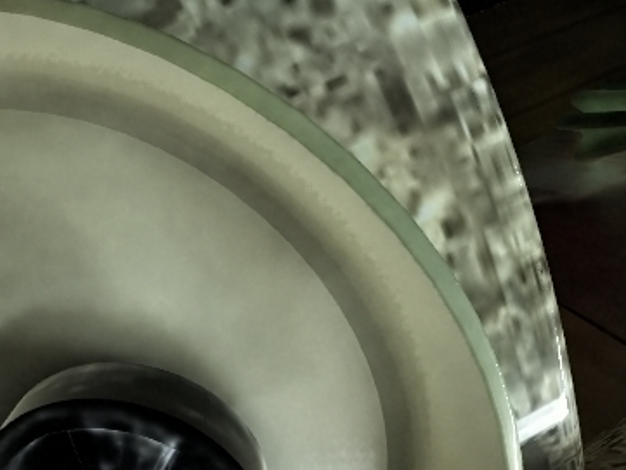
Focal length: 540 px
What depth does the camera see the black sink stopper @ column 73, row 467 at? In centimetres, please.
13.3
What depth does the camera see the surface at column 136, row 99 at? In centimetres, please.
12.2
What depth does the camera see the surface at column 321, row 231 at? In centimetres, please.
13.6
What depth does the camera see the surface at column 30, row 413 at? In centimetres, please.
12.1
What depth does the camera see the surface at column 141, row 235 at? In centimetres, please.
13.8
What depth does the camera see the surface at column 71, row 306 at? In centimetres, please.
13.9
